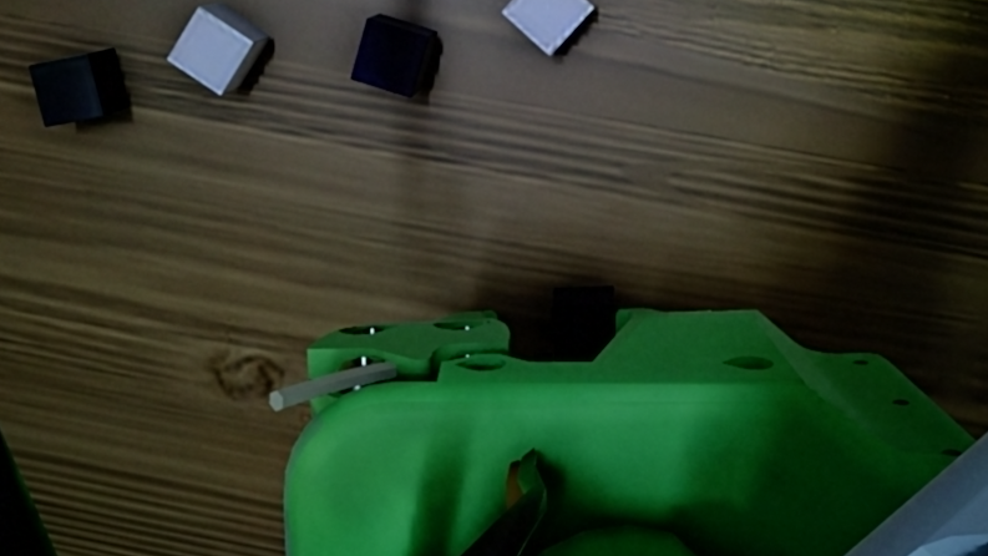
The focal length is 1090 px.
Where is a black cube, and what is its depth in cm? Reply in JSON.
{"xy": [94, 85], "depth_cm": 18.5}
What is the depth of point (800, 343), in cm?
19.6
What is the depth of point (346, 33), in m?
0.191
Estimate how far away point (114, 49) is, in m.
0.193
